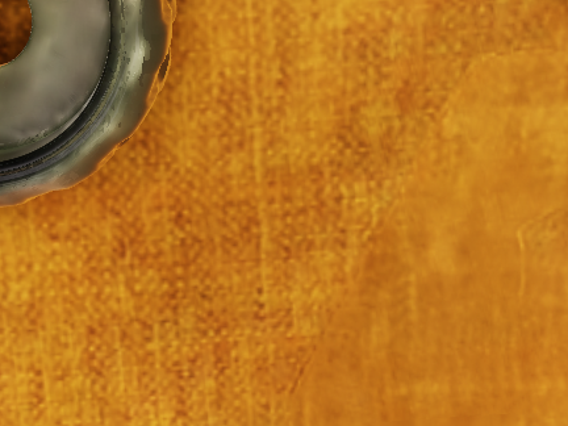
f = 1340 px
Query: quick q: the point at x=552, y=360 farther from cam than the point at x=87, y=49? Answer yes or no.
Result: Yes.
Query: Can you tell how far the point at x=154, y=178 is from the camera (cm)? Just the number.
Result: 24.2
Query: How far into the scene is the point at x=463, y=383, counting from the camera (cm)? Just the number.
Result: 25.0
